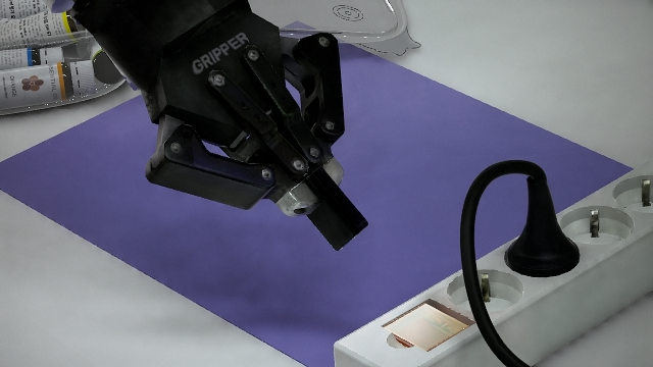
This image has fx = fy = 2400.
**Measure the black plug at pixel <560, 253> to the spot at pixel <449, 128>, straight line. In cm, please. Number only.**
22

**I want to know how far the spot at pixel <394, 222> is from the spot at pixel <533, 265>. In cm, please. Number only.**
14

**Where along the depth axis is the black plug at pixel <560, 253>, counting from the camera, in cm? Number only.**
122

